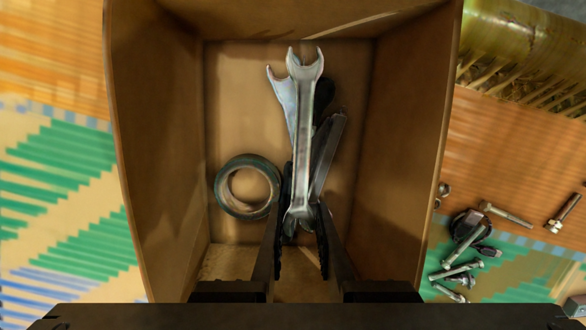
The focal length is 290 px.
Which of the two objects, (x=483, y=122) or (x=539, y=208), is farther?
(x=539, y=208)

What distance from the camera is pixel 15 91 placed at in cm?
23.5

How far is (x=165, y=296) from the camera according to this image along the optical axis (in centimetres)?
16.8

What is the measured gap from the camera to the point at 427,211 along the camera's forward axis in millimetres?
143

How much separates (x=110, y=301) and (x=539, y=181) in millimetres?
431

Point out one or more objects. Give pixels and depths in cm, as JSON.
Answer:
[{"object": "bolt", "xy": [559, 219], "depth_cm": 26.0}, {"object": "silver open-ended wrench", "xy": [305, 101], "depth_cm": 17.0}, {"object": "tape roll", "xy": [271, 173], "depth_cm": 21.6}, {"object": "small black usb cable", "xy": [456, 225], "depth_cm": 26.2}]

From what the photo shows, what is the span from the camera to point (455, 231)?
10.32 inches

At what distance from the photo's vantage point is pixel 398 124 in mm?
168

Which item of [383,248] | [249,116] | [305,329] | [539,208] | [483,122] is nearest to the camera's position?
[305,329]

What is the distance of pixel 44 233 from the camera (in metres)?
0.273

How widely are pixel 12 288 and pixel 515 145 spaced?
1.646ft

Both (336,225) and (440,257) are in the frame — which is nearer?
(336,225)

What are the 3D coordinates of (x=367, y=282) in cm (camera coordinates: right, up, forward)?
(2.8, -4.4, 10.7)

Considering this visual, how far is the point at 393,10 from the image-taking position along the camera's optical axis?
137mm

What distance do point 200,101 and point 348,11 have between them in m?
0.122

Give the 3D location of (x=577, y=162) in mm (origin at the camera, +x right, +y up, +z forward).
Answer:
(251, 3, 252)

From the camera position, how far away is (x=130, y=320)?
0.283 feet

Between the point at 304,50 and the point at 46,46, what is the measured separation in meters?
0.204
